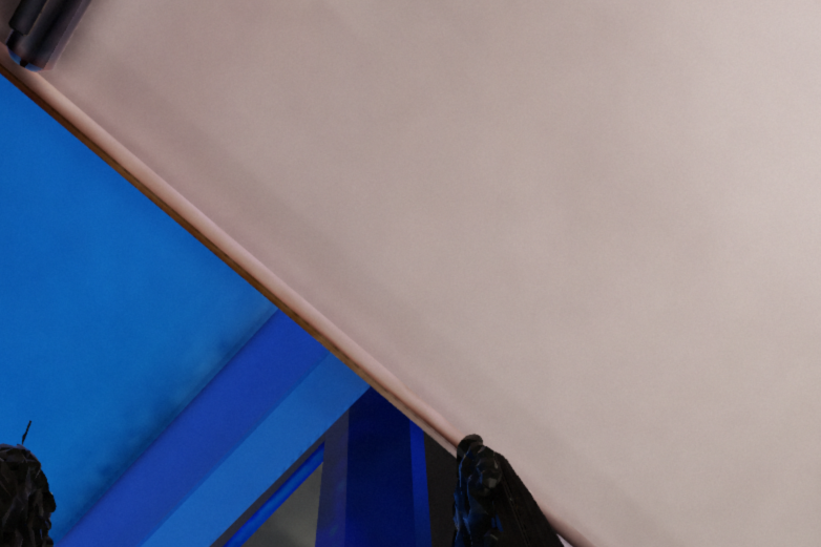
the black pen near column 37, row 19 sideways distance from gripper: 1.8 inches to the left.
distance, fingertips to the point at column 120, row 207: 10.1 inches.
fingers to the black pen near column 37, row 19 forward along the tool axis: 4.7 inches.
